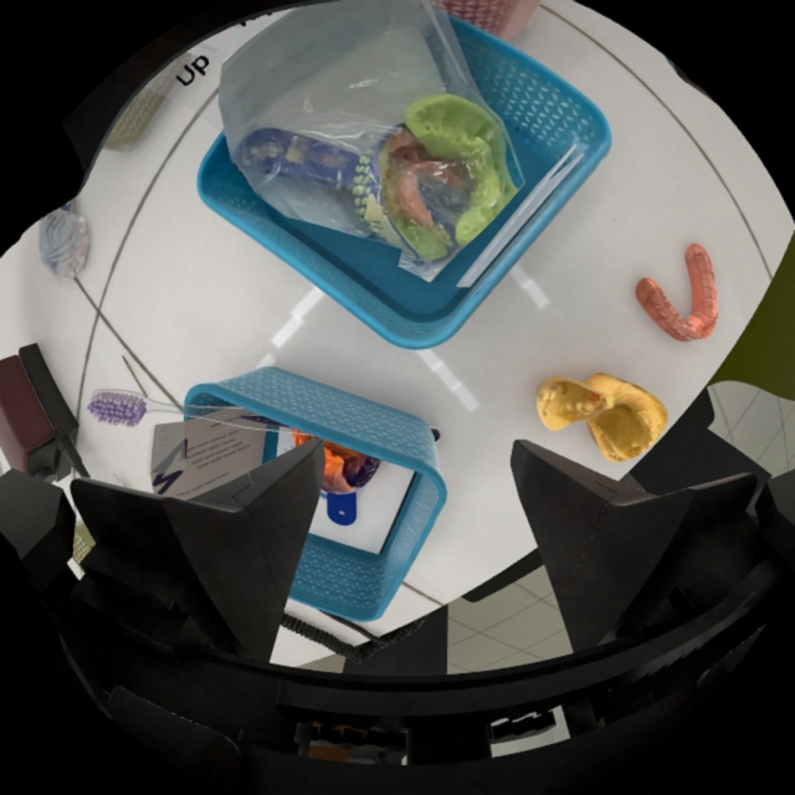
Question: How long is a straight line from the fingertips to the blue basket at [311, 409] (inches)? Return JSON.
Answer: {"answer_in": 3.0}

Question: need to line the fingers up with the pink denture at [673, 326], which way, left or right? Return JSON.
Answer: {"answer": "right"}

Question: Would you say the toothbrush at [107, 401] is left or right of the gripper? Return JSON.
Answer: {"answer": "left"}

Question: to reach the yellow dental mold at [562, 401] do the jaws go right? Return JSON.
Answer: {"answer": true}

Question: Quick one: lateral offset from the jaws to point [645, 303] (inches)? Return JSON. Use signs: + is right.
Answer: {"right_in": 5.9}

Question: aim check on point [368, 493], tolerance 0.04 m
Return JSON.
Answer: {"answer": false}

